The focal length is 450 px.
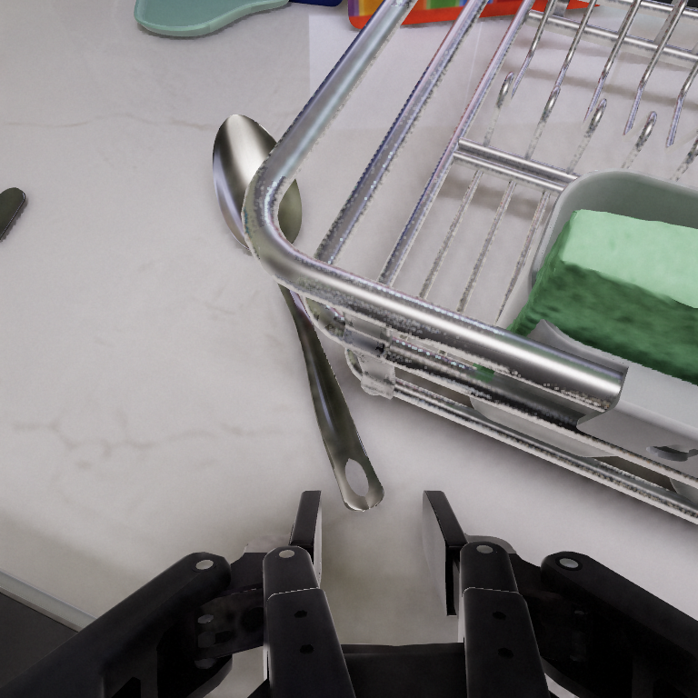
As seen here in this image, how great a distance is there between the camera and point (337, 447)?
8.06 inches

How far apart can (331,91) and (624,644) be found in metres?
0.155

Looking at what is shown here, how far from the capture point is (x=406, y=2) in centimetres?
14.8

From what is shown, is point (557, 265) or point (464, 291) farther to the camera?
point (464, 291)

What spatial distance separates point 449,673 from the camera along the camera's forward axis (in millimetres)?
78

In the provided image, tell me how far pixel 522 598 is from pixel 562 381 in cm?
4.3

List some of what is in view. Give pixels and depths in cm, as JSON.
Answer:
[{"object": "metal spoon", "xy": [346, 435], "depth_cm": 20.8}]

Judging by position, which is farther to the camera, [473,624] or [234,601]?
[234,601]

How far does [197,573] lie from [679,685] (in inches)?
3.79

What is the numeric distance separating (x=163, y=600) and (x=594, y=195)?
0.132 m

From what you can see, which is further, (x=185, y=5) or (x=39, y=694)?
(x=185, y=5)

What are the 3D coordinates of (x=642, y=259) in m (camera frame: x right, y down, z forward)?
(0.045, -0.014, 0.069)

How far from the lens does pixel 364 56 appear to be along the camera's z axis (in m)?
0.135

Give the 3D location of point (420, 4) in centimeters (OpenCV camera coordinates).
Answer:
(6.1, -29.4, 38.5)

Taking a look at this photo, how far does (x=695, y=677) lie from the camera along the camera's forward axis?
77 mm

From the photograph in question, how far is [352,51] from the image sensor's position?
134mm

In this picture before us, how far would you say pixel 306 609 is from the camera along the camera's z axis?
85 millimetres

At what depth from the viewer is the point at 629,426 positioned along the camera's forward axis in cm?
9.2
